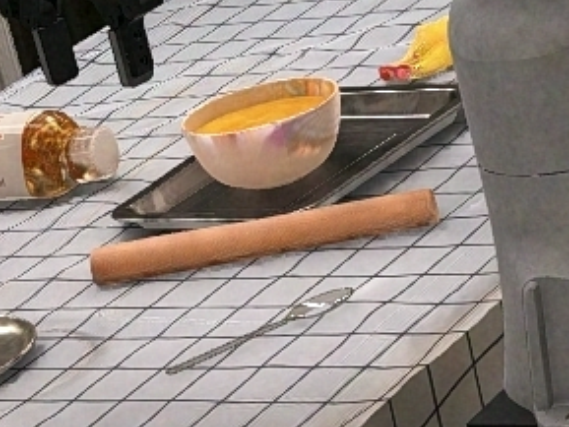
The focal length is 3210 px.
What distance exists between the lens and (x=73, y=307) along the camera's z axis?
2173 mm

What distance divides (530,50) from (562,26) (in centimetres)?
2.1

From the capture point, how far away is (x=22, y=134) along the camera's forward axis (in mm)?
2413

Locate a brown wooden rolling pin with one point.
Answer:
[217, 241]

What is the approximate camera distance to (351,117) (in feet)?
7.962

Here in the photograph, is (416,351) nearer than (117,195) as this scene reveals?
Yes

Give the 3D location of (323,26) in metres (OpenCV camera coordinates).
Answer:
(0.033, -0.158, 2.714)

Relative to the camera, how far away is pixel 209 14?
2838 millimetres

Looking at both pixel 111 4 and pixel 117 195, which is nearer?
pixel 111 4

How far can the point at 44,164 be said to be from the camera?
240.4 cm

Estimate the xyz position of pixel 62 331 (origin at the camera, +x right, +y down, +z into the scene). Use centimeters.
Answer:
(-14.8, 7.9, 213.4)

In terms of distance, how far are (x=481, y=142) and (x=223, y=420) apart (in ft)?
0.878

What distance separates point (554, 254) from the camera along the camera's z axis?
1741 mm

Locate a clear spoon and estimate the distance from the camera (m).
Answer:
(306, 307), 2.051 m

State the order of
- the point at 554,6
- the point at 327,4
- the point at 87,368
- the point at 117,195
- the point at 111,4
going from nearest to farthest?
the point at 554,6 → the point at 111,4 → the point at 87,368 → the point at 117,195 → the point at 327,4

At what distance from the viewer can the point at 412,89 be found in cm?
239.6

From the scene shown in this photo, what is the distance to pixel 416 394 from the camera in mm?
1906

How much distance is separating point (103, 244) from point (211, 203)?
85 millimetres

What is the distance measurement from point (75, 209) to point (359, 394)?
0.529m
